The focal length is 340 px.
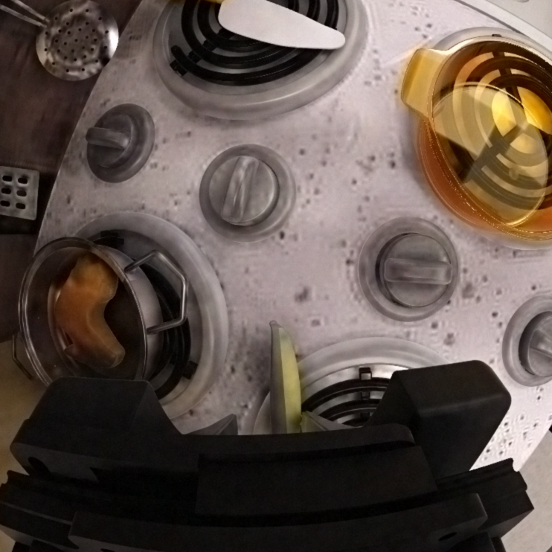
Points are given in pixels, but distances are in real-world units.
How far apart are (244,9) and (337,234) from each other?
0.137m

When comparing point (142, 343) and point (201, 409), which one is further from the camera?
point (201, 409)

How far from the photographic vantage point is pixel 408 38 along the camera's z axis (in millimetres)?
154

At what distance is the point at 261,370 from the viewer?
7.33 inches

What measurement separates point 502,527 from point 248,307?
6.35 inches

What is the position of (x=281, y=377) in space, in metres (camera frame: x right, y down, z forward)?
(0.003, 0.046, 0.150)

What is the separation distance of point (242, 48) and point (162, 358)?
177 mm

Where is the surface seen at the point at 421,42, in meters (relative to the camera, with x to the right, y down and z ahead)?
(0.086, -0.135, 0.153)

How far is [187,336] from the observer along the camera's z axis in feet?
0.572

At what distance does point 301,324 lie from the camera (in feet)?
0.590

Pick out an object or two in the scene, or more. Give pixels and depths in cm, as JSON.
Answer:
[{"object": "silver slotted spatula", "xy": [33, 183], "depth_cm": 16.4}, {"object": "orange pot", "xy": [500, 119], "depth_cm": 13.1}, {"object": "toy food", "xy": [91, 288], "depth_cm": 15.8}, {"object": "stove knob", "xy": [250, 193], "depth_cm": 16.7}, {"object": "silver round skimmer", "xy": [99, 51], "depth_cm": 15.9}]

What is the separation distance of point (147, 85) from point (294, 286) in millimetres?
160

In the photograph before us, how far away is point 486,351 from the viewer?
0.529 feet

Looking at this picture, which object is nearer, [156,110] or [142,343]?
[142,343]

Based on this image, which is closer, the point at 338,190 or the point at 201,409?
the point at 338,190

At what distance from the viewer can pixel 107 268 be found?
0.159m

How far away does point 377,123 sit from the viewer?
16.3 cm

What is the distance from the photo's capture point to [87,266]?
15.7cm
